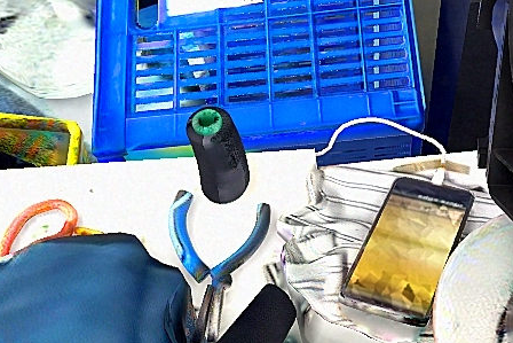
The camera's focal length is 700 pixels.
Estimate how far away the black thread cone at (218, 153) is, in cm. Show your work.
Actual size ~ 4.4 cm
Endpoints: (196, 160), (243, 147)
Size in the image = sqrt((243 - 196)**2 + (160 - 147)**2) = 49 px
Depth = focal length * actual size / size in the image = 700 * 4.4 / 49 = 62.9 cm
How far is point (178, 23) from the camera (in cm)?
85.7
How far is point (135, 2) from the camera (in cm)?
87.0
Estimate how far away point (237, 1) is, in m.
0.86
